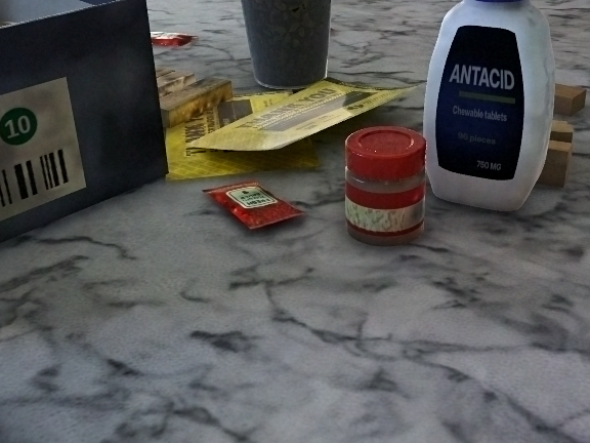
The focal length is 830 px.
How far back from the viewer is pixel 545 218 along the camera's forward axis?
0.47m

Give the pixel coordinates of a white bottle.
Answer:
(475,61)

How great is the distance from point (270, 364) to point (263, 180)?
0.19 meters

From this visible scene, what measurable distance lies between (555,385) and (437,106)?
7.21 inches

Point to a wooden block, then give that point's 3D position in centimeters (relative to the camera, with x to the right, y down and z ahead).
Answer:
(198,92), at (-7.5, -9.9, 63.9)

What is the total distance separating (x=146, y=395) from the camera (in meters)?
0.35

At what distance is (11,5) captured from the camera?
25.06 inches

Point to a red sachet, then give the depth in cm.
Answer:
(257, 203), 48.9 cm

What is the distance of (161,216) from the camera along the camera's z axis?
0.50 metres

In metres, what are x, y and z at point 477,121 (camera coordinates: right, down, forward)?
(0.102, -0.056, 0.460)

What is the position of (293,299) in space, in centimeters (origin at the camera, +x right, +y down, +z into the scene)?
(-0.1, 3.9, 41.2)

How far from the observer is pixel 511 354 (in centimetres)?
36.7

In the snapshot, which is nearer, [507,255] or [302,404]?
[302,404]

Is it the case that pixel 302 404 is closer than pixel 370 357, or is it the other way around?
pixel 302 404

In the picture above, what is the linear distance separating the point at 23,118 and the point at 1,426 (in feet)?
0.62

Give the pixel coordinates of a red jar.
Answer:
(392, 215)

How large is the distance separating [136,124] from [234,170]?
7.0cm

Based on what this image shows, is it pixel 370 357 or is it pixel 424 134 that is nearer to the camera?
pixel 370 357

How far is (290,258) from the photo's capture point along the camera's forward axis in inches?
17.61

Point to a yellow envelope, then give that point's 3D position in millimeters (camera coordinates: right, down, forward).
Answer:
[284,114], at (-8, -78, 606)

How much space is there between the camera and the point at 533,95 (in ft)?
1.45

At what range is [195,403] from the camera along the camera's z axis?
347 mm
